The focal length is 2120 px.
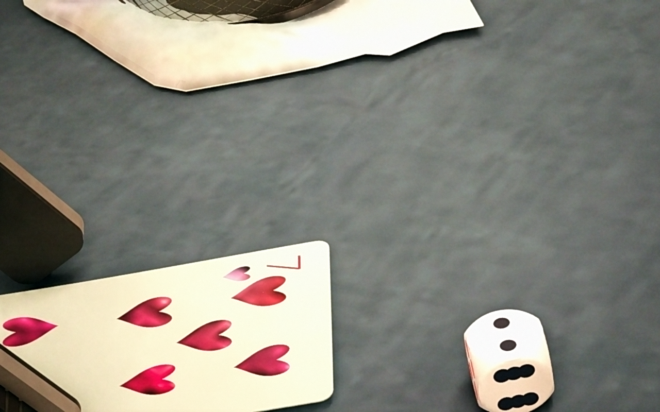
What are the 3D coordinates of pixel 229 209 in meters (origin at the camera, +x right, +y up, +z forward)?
(-0.025, -0.001, 0.532)

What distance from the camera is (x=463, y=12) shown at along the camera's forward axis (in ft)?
1.903

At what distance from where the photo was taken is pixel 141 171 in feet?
1.808

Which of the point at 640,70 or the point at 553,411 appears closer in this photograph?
the point at 553,411

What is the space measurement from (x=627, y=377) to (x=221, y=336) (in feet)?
0.312

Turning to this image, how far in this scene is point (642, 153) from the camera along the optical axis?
52.4cm

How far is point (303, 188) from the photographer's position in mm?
534

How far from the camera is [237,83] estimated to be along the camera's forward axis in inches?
22.69

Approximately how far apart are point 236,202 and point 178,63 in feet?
0.199

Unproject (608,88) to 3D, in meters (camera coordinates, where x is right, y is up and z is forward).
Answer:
(0.072, 0.030, 0.547)

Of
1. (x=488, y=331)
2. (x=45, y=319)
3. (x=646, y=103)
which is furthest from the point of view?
(x=646, y=103)

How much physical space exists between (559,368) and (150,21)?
0.599 feet

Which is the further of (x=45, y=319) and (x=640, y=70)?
(x=640, y=70)

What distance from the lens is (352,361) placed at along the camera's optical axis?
480 mm

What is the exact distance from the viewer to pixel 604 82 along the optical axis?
550mm

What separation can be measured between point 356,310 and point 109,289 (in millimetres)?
62

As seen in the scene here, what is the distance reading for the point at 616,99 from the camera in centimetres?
54.3

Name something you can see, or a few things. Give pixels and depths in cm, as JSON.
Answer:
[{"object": "white die", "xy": [495, 352], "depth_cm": 45.0}]
